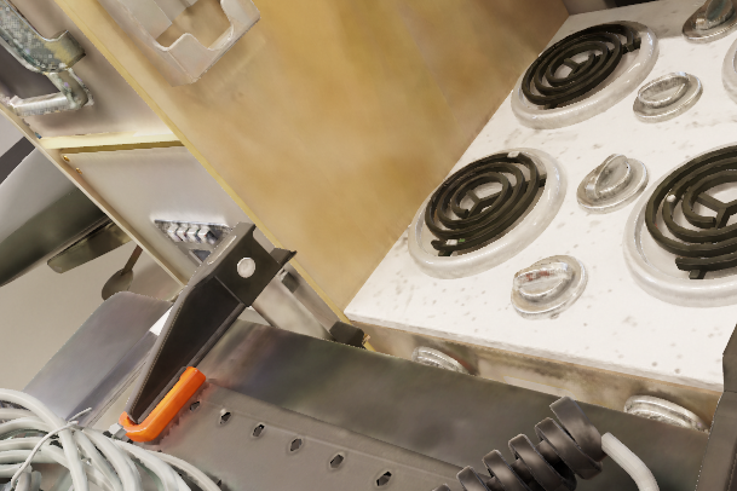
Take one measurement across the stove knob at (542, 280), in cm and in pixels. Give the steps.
True size ≈ 3.7 cm
Edges: (520, 291), (571, 266)
Apparent size = √((571 − 520)² + (291 − 266)²) = 57 px
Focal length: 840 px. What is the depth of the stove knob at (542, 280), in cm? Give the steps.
Distance from the camera = focal length × true size / apparent size = 840 × 3.7 / 57 = 54.5 cm
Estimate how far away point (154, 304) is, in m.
0.481
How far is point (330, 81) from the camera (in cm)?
63.2
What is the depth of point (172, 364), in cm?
36.8
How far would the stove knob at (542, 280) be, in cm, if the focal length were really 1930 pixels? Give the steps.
Distance from the camera = focal length × true size / apparent size = 1930 × 3.7 / 57 = 125.3 cm
